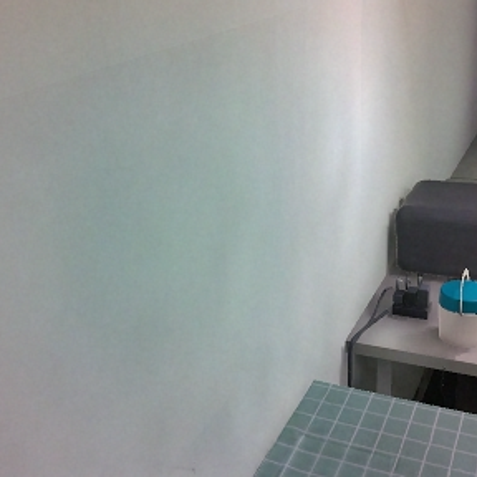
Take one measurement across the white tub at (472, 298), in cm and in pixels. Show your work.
True span ~ 16.3 cm
Opposite edges: (465, 270), (465, 347)
Span in pixels = 347 - 270 = 77 px
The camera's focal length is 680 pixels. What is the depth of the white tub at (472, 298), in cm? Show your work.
Depth = focal length * true span / span in pixels = 680 * 16.3 / 77 = 143.9 cm
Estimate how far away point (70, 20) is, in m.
0.60
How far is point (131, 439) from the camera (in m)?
0.77
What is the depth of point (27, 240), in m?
0.58
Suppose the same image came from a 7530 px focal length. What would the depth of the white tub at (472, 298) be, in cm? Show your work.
Depth = focal length * true span / span in pixels = 7530 * 16.3 / 77 = 1594.0 cm
